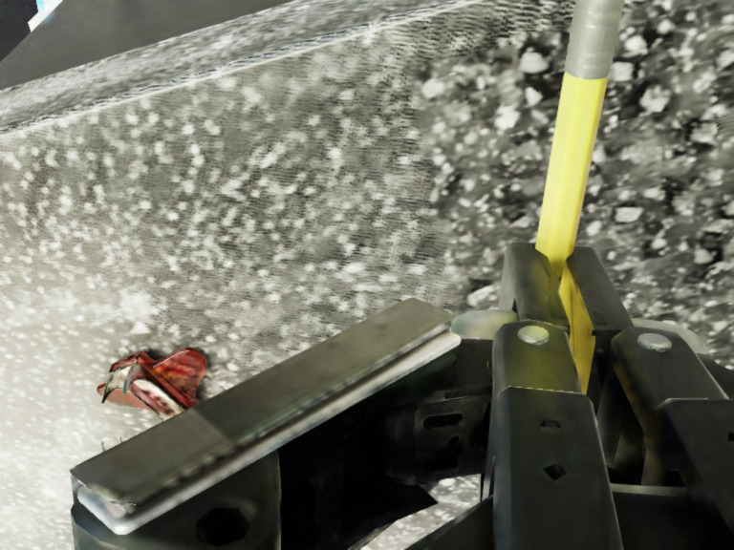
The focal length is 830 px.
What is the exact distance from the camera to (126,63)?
0.725 feet

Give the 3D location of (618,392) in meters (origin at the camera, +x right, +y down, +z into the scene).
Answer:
(0.039, 0.018, 0.127)

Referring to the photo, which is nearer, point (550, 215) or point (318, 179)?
point (550, 215)

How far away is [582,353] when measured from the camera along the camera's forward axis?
14.3cm

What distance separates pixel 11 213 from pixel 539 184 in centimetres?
14.1

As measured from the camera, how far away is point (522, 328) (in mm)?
128

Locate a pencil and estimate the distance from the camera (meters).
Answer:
(567,156), 0.147 meters

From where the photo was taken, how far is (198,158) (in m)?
0.210

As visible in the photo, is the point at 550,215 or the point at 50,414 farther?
the point at 50,414

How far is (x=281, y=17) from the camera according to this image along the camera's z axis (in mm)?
210

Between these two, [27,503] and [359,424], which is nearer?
[359,424]

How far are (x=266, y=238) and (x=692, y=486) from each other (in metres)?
0.148

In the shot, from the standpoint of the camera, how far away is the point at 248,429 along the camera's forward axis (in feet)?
0.311

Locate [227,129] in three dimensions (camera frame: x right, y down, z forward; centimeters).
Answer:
(-3.4, -3.6, 20.4)

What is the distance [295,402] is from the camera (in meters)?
0.100

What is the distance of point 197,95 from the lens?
199 millimetres

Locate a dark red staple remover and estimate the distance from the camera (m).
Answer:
(157, 378), 0.252 m

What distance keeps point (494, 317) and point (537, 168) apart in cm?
7.3

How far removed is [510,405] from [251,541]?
0.117 feet
